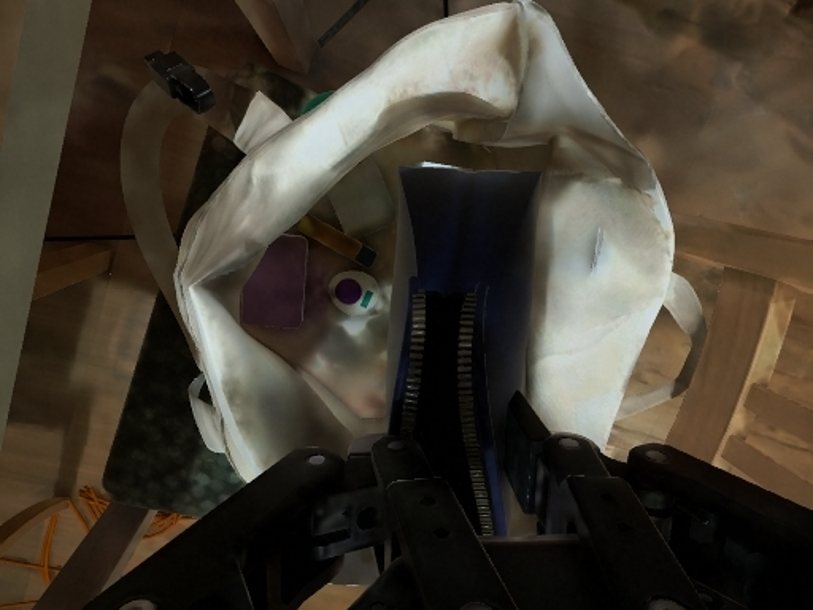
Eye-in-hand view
Calculate the gripper-frame translation, excluding approach, that aligns the gripper with the small rounded white container seen at x=348, y=286. In mm, please.
Answer:
left by 47, up by 0
Calculate the gripper-frame translation, excluding approach, that aligns the gripper with the orange-brown lip balm seen at x=316, y=231. In mm, please.
Answer:
left by 71, up by 46
Approach-axis distance from fingertips to the small rounded white container seen at x=348, y=286, please. In mm, please. Number only.
Answer:
267
if the hand moves 120 mm straight ahead, does it still fall short of the orange-brown lip balm seen at x=316, y=231
Answer:
Yep.
